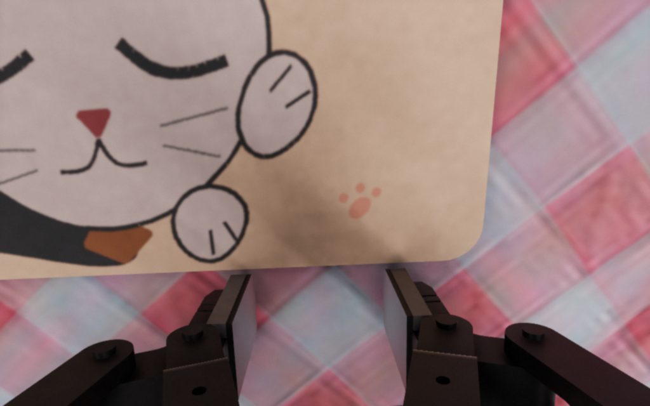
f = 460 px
[request] What's the z-distance of the point at (57,189) from the camera, in millimetres? Reply in plain English.
[reply] The camera is separated from the point at (57,189) by 140 mm.
[request] Compute the depth of the point at (80,83) in camera coordinates. Answer in millimetres. Reply in plain English.
[reply] The depth of the point at (80,83) is 129 mm.
[request] How far away from the viewer does the point at (440,118) sit, in millimetres? Reply in plain English.
[reply] Measured from the camera, the point at (440,118) is 135 mm away.
[request] What is the depth value of the point at (253,179), in millimetres? Reply in plain English.
[reply] Measured from the camera, the point at (253,179) is 140 mm away.
[request] Looking at this photo, what's the depth of the point at (423,159), in millimetres? Reply in plain English.
[reply] The range from the camera to the point at (423,159) is 139 mm.
[request] the depth at the point at (462,368), in millimetres? Reply in plain English.
[reply] The range from the camera to the point at (462,368) is 84 mm.
[request] I need to know: is the point at (79,258) over 85 mm from the camera? Reply YES or NO.
[reply] YES
[request] If you measured straight from the point at (80,83) to the point at (253,179) with a ruler, what would you get, in millimetres? Reply in plain English.
[reply] The real-world distance between the point at (80,83) and the point at (253,179) is approximately 55 mm.
